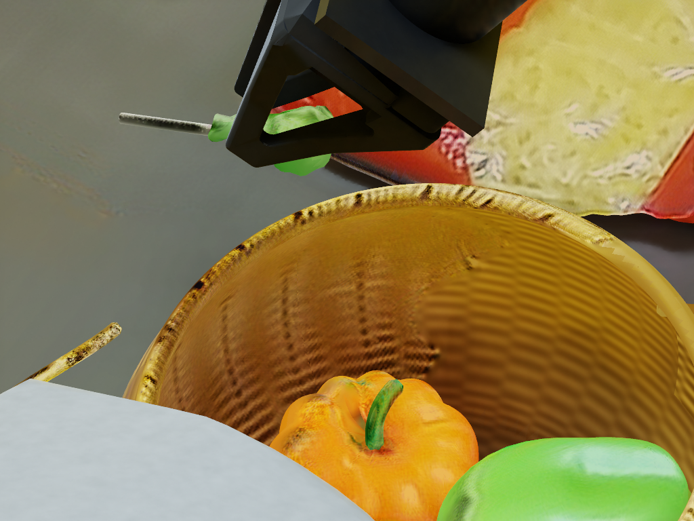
pixel <448, 146> or pixel <598, 475> nearer to camera
a. pixel <448, 146>
b. pixel <598, 475>
=> b.
How far is pixel <438, 203> from me, looking through this camera?
a. 87.8 cm
b. 201.1 cm
c. 132.9 cm
=> a.
By how much does the camera's distance to pixel <596, 176> exceed its distance to pixel <414, 7>?
a. 19.1 cm
b. 13.5 cm
c. 9.5 cm
d. 27.2 cm
=> d.
Give me the range from the camera to pixel <590, 190>.
a. 22.7 cm
b. 102.0 cm
c. 216.4 cm
d. 48.1 cm
=> b.
Find the depth of pixel <440, 163>.
a. 190.9 cm
b. 644.7 cm
c. 350.8 cm
d. 103.9 cm
=> d.
Please give distance of pixel <596, 176> from pixel <448, 146>.
a. 3.4 cm
b. 6.8 cm
c. 4.8 cm
d. 2.4 cm
=> b.
